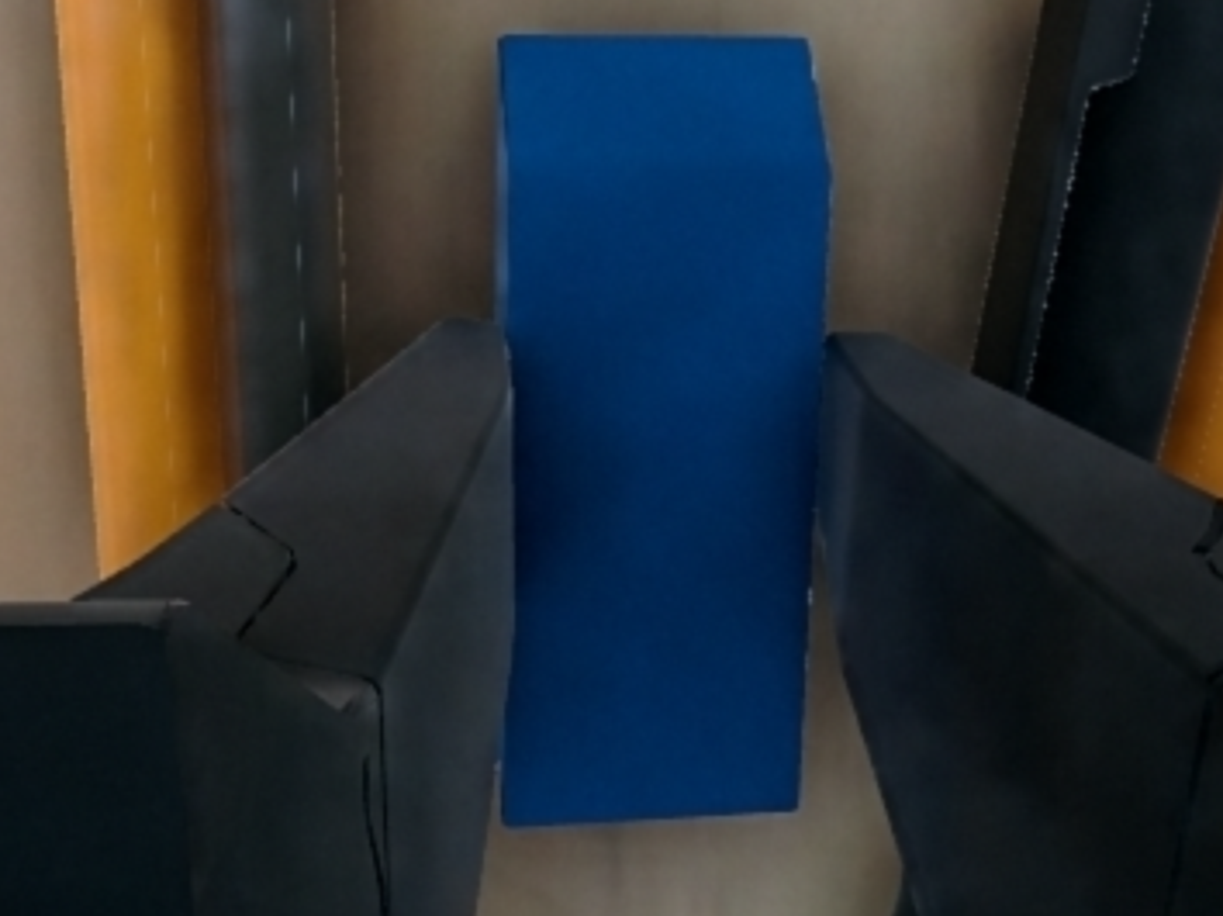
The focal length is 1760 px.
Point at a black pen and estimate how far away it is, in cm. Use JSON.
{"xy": [1096, 167], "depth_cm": 10.8}
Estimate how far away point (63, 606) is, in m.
0.037
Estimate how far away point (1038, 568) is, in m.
0.074
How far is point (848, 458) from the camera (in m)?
0.100
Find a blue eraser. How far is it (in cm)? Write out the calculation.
Position in the image: (627, 661)
Opposite edges: (663, 35), (663, 818)
Span in pixels = 818 - 35 = 783 px
Real span ≈ 4.9 cm
Depth = focal length * real span / span in pixels = 1760 * 4.9 / 783 = 11.0 cm
